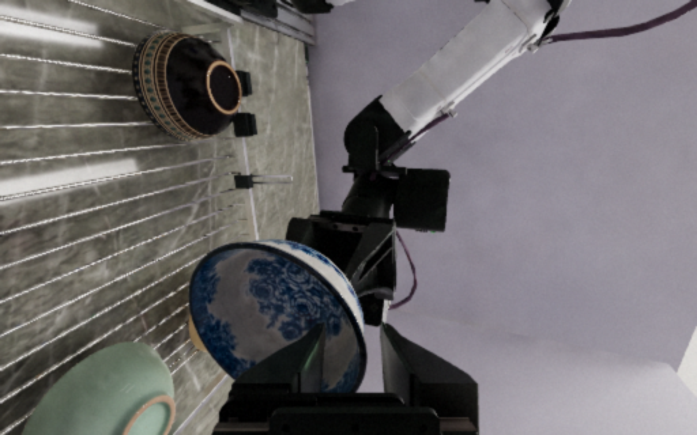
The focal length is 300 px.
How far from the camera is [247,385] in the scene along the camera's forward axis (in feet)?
0.339

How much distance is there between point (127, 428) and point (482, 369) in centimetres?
68.6

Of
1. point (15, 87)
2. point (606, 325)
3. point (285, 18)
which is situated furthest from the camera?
point (606, 325)

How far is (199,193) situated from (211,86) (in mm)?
174

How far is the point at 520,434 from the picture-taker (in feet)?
1.805

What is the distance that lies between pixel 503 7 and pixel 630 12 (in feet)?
1.394

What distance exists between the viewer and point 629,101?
1.834 feet

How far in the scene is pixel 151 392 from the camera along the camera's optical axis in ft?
0.877

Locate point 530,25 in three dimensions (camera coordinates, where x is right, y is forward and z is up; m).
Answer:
(0.180, 0.296, 0.191)

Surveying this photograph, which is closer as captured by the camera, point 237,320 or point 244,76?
point 237,320

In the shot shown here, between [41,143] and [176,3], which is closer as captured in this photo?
[41,143]

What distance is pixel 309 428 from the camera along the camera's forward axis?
0.088 m

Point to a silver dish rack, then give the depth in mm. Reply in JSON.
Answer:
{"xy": [245, 127], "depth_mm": 392}

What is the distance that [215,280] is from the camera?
0.646 feet

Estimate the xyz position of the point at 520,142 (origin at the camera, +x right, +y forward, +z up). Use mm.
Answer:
(370, 641, 163)

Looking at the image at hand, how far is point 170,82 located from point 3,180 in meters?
0.153

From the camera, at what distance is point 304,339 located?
0.149 meters

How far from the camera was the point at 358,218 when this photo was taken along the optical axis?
0.275m
